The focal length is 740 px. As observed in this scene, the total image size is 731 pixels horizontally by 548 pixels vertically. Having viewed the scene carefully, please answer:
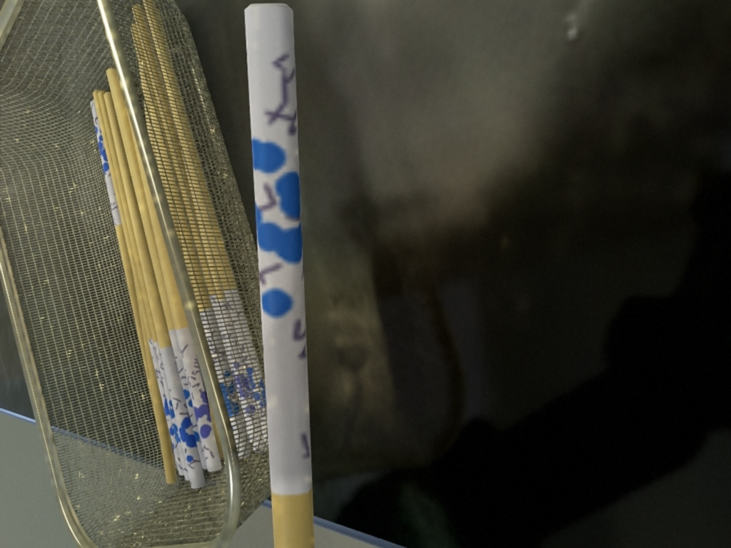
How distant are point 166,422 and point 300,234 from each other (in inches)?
13.41

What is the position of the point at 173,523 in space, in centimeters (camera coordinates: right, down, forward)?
(-9.8, 12.8, 38.1)

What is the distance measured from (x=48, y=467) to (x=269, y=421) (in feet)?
1.194

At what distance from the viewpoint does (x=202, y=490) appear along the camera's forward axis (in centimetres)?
39.9

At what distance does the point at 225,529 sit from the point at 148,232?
0.184m

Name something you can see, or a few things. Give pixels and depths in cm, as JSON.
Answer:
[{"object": "chopstick", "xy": [291, 372], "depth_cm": 11.9}, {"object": "metal mesh basket", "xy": [193, 519], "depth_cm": 36.5}]

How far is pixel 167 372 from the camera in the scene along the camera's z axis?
407 millimetres

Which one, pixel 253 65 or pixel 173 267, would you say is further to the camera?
pixel 173 267

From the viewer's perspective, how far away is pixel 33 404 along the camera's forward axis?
43.7cm

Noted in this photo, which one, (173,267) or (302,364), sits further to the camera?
(173,267)

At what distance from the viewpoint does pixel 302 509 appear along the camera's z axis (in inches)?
4.94

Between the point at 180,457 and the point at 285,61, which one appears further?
the point at 180,457

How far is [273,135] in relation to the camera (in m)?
0.110

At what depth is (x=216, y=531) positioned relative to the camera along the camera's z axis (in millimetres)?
326

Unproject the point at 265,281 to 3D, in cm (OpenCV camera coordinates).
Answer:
(-1.6, 0.1, 11.6)

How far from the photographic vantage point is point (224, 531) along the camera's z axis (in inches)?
11.30

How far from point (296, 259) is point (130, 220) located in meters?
0.331

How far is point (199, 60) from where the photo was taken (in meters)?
0.366
